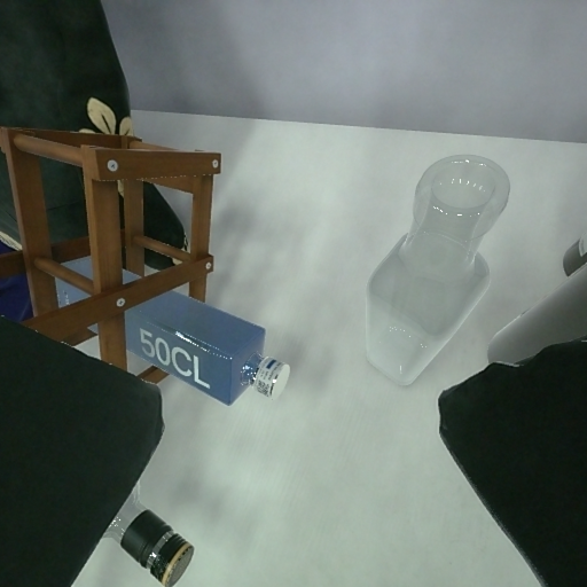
[request] What is the direct line distance between the blue square bottle @ (222, 337) and the brown wooden wine rack @ (110, 154)? Answer in mm. Answer in a sentence.
[reply] The vector from the blue square bottle @ (222, 337) to the brown wooden wine rack @ (110, 154) has a length of 164 mm.
[request] From the viewpoint of this shot, is the brown wooden wine rack @ (110, 154) under 300 mm away?
[reply] yes
[request] What is the depth value of the surface at (170, 44)? Answer in mm. Answer in a sentence.
[reply] Measured from the camera, the surface at (170, 44) is 513 mm away.
[request] Please tell me the depth of the clear slim bottle @ (399, 325) as seen from the camera. Answer in mm. Answer in a sentence.
[reply] The distance from the camera to the clear slim bottle @ (399, 325) comes out to 174 mm.
[request] Let me check the distance from the surface at (170, 44) to the clear slim bottle @ (399, 325). Answer in mm. Reply in plain English.
[reply] Straight-line distance, the surface at (170, 44) to the clear slim bottle @ (399, 325): 615 mm.
